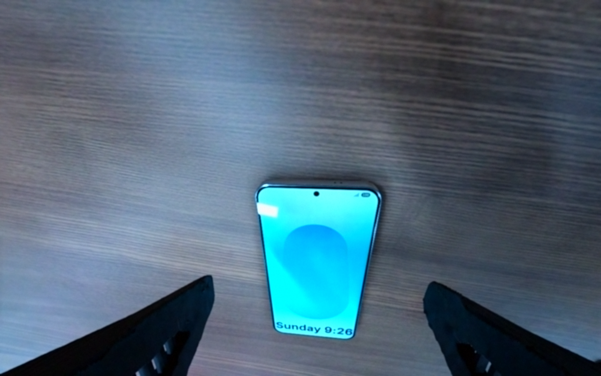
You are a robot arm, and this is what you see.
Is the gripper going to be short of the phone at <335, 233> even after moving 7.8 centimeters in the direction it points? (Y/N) N
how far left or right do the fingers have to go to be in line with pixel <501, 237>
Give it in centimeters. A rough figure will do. Approximately 12 centimeters to the right.
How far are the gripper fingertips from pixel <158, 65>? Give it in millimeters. 127 millimeters.
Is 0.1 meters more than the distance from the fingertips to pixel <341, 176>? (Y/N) Y
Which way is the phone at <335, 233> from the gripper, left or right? That's right.
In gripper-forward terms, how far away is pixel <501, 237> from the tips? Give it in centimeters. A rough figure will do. 4 centimeters in the pointing direction.
